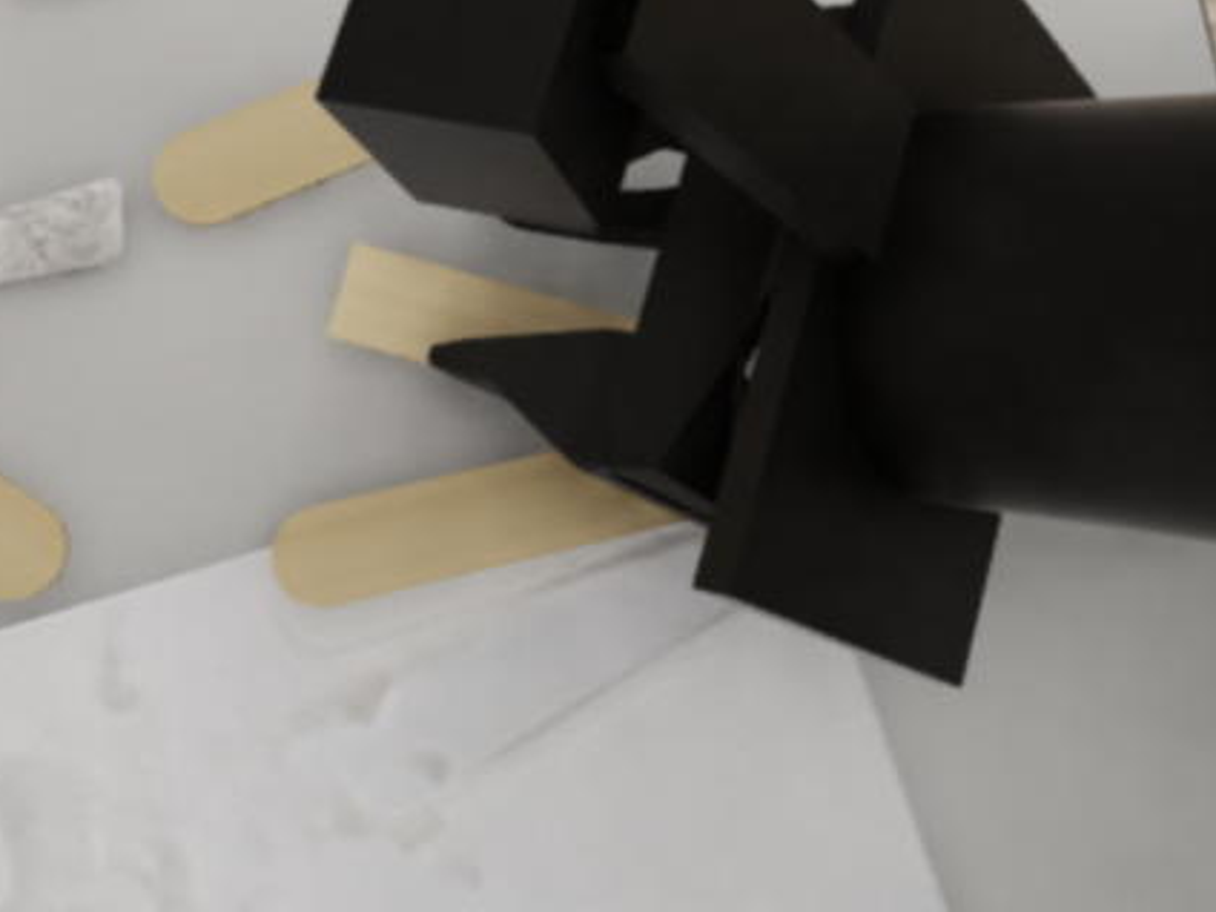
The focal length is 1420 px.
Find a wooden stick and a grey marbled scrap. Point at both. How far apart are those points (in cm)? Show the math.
Wooden stick: pixel (311, 139), depth ≈ 27.5 cm
Grey marbled scrap: pixel (61, 228), depth ≈ 26.5 cm
Difference in the image plane ≈ 4.8 cm
Depth difference = 27.5 - 26.5 = 1.0 cm
Distance = √(difference in the image plane² + depth difference²) = √(4.8² + 1.0²) = 4.9 cm
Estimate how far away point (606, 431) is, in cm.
19.4
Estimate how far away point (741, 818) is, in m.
0.271
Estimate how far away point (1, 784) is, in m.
0.253
